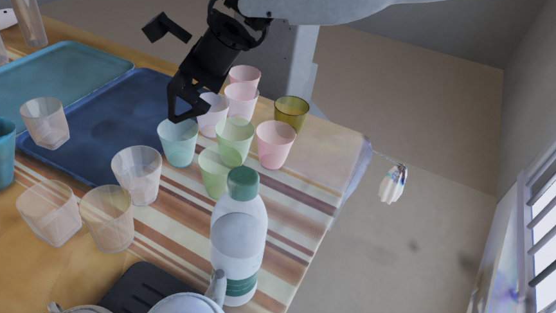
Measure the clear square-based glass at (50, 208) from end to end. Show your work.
True size: about 9.4 cm
Endpoints: (33, 185), (71, 236)
Apparent size = sqrt((71 - 33)^2 + (236 - 185)^2) = 64 px
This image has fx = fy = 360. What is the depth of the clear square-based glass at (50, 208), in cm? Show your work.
Depth = focal length * true size / apparent size = 360 * 9.4 / 64 = 52.9 cm
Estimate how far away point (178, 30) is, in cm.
51.4
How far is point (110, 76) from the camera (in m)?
0.90
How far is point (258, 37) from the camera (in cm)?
90.5
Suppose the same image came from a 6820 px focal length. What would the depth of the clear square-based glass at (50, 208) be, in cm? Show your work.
Depth = focal length * true size / apparent size = 6820 * 9.4 / 64 = 1001.7 cm
